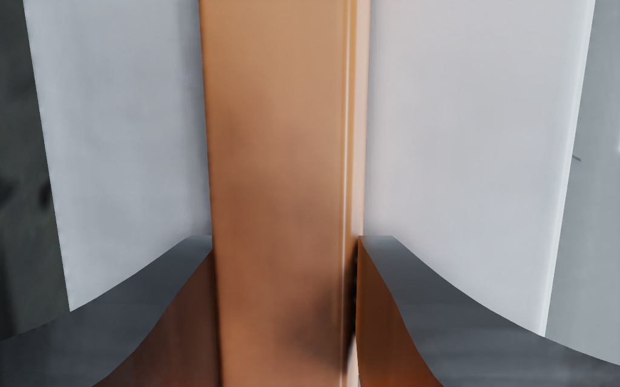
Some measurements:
Let me know the depth of the spot at 166,82. No need to be exact. Say it as you would aloud.
=> twelve centimetres
the depth at the spot at 547,291? No need to be exact. Say it as you would aloud.
=> twelve centimetres
The spot at 166,82 and the spot at 372,297: distance? No need to be exact. Say it as you would aloud.
=> six centimetres
How far does the spot at 401,128 sit from the spot at 465,286? No need to be exact. Say it as you would aloud.
=> three centimetres
distance camera the spot at 401,128
No need to be exact. Say it as you would aloud.
=> eleven centimetres
What's the camera depth reading for the spot at 465,286? No need to be exact. Say it as you would aloud.
=> twelve centimetres
what's the real distance the spot at 230,341 to the spot at 547,291
No need to be exact. Say it as you would aloud.
=> six centimetres
